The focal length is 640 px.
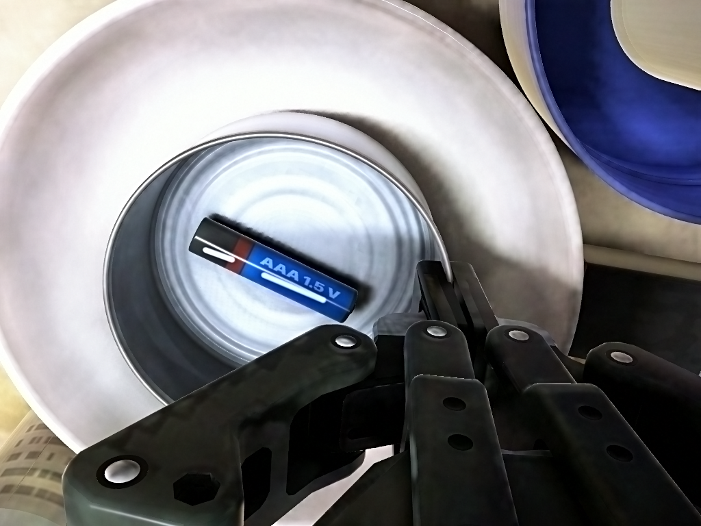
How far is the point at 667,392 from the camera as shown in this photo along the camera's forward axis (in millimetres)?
112

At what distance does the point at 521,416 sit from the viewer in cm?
10.7

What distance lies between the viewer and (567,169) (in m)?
0.19

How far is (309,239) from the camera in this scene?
184 millimetres

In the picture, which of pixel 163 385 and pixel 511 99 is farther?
pixel 163 385

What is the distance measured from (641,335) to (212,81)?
141 millimetres

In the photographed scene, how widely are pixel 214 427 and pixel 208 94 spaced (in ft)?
0.34

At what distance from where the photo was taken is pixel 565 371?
0.11m

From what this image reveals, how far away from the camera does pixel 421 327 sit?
125 millimetres

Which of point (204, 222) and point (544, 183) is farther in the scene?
point (204, 222)

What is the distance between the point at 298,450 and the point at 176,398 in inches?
2.39

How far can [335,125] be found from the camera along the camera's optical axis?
0.535 feet

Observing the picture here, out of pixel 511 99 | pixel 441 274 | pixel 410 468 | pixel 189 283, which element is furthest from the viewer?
pixel 189 283

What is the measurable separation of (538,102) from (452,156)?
0.03 m

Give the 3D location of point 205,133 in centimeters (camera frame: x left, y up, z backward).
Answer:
(4.0, 3.6, -17.7)

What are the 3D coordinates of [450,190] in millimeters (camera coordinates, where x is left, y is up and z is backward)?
(-28, 20, -178)

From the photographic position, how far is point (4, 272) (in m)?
0.16
